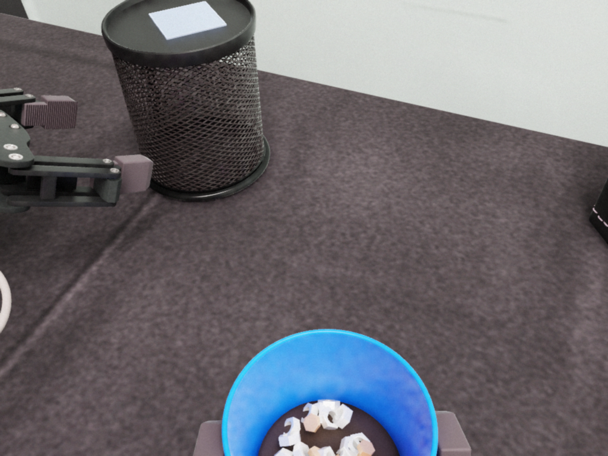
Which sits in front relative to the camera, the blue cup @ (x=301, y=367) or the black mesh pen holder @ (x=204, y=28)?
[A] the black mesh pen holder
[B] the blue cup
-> B
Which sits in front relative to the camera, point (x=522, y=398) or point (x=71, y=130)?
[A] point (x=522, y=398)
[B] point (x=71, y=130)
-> A
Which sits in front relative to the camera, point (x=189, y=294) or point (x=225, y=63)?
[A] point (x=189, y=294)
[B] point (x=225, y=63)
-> A
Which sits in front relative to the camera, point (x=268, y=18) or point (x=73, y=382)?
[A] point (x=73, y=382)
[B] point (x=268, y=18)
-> A
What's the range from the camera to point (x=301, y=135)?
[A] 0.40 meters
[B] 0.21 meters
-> A
